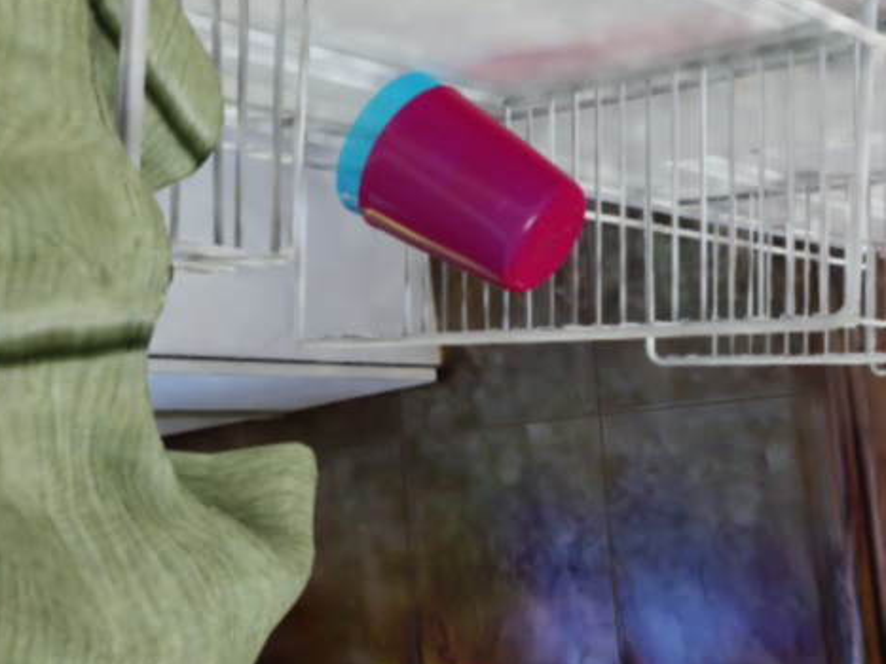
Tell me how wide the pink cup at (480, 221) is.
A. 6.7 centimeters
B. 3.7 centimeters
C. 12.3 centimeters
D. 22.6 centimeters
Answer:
A
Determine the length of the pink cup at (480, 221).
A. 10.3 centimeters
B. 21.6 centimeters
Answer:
A
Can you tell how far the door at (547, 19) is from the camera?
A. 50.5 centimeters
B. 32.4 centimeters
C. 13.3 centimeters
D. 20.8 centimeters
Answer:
A
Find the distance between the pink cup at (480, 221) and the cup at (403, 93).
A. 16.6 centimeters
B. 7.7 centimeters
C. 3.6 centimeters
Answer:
B
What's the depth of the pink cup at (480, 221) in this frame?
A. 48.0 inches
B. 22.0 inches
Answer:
B
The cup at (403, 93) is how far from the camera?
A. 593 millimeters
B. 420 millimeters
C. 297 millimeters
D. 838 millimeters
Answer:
A
